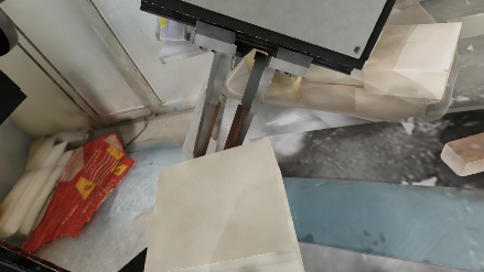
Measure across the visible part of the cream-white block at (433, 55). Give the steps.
Real size ≈ 5.1 cm
Edges: (403, 46), (452, 61)
Size in the image = √((452 − 403)² + (61 − 46)²) = 51 px
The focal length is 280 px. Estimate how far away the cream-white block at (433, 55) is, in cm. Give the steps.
Distance from the camera = focal length × real size / size in the image = 280 × 5.1 / 51 = 28.0 cm
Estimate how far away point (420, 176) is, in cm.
26.5
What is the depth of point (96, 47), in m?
1.564
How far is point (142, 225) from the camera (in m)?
1.429
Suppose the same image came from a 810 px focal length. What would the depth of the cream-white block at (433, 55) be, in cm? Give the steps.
Distance from the camera = focal length × real size / size in the image = 810 × 5.1 / 51 = 81.0 cm
